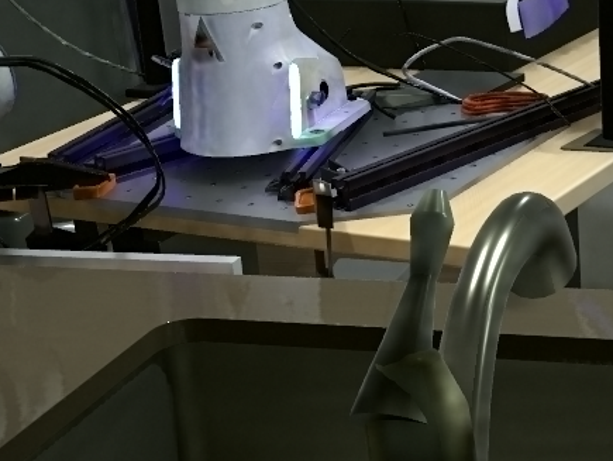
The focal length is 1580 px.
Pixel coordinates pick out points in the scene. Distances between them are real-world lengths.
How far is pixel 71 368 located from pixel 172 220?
1.417 ft

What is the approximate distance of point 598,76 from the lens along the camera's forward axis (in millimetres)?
1914

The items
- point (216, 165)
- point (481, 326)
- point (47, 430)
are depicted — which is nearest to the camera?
point (481, 326)

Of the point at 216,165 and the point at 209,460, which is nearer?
the point at 209,460

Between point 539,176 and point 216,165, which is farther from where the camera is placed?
point 216,165

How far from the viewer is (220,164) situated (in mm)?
1669

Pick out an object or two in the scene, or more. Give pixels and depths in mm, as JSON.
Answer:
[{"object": "tap lever", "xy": [405, 323], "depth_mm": 641}]

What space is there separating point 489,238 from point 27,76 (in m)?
1.960

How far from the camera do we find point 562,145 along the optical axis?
162.8 cm

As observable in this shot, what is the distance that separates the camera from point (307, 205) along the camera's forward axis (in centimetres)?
148.1

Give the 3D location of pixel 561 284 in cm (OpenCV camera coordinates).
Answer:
(13.1, 2.7, 80.7)

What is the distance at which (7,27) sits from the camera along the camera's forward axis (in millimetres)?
2552

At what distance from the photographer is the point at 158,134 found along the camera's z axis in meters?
1.808

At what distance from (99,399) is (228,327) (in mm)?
121

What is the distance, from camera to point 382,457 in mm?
633

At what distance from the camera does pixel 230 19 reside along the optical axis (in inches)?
61.08

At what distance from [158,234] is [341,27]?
1.725ft

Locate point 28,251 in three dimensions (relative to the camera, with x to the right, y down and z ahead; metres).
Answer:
(-0.274, 0.021, 1.569)
